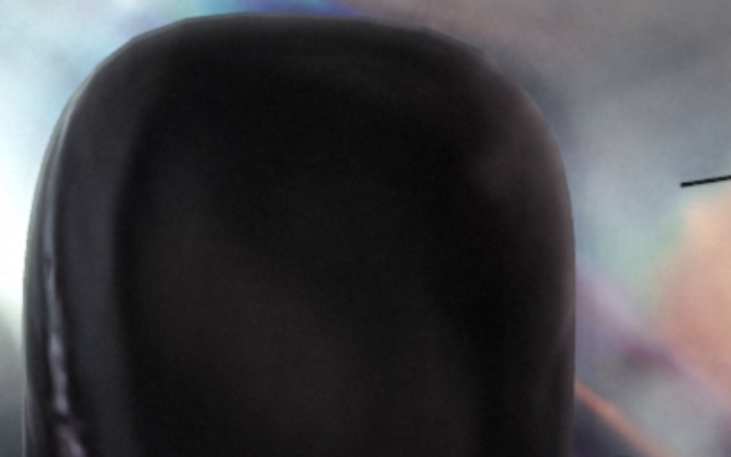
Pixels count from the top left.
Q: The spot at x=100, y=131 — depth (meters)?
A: 0.104 meters
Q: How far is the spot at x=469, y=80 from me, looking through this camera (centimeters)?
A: 11.1 centimeters
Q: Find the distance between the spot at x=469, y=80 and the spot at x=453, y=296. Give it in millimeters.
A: 28 millimeters
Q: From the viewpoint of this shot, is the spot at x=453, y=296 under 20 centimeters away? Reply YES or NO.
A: YES
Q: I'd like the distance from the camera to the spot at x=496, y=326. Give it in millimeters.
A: 112 millimeters
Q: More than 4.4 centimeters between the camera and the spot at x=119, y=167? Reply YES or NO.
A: YES
